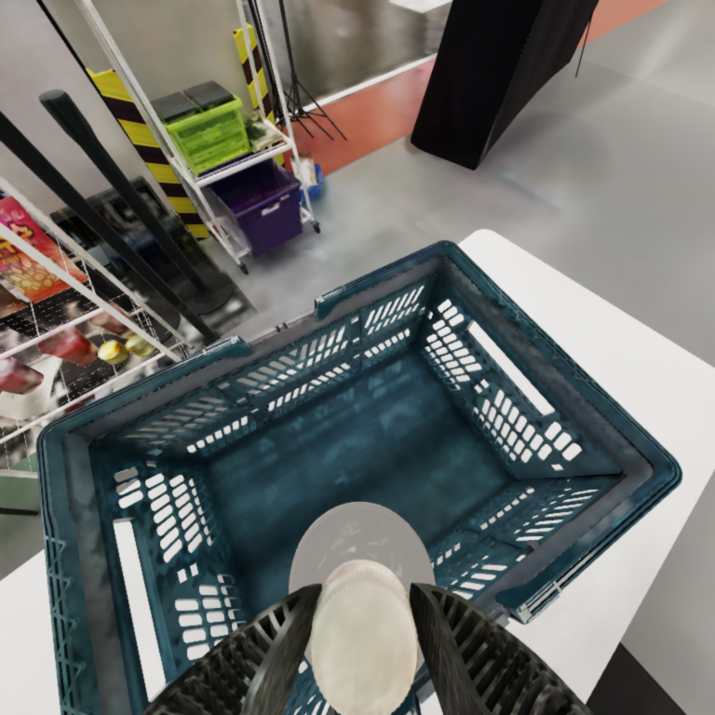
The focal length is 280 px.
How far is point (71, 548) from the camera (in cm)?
19.8
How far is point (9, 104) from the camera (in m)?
1.066
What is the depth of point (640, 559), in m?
0.400
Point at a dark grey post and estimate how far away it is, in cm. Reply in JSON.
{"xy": [214, 288], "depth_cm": 154.1}
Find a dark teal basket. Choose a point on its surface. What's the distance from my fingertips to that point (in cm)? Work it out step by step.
Where the fingertips would meet: at (362, 583), depth ≈ 10.0 cm
Dark teal basket: at (396, 440), depth ≈ 46.4 cm
Forward = object depth − fingertip depth = 46.4 − 10.0 = 36.4 cm
Right of the fingertips ≈ 6.2 cm
Down from the fingertips ≈ 5.7 cm
Distance = √(forward² + right² + down²) = √(36.4² + 6.2² + 5.7²) = 37.4 cm
